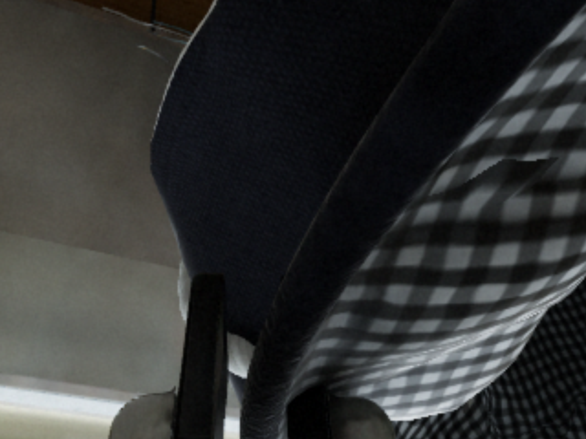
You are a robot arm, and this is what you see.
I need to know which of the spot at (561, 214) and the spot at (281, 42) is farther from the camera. spot at (281, 42)
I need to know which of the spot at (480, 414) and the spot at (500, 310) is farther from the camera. spot at (480, 414)
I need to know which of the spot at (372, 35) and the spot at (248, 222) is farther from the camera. spot at (248, 222)
